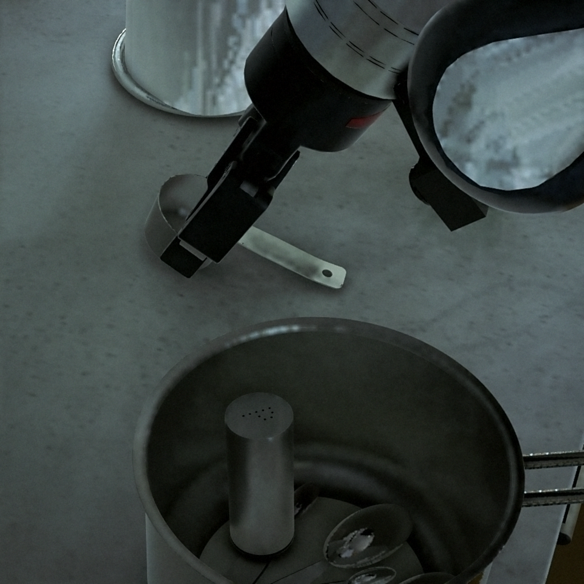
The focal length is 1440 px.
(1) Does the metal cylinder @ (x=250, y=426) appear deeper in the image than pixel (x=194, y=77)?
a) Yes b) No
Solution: b) No
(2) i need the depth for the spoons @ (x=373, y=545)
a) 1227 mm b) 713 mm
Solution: b) 713 mm
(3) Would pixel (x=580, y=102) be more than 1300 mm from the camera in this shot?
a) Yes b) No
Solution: b) No
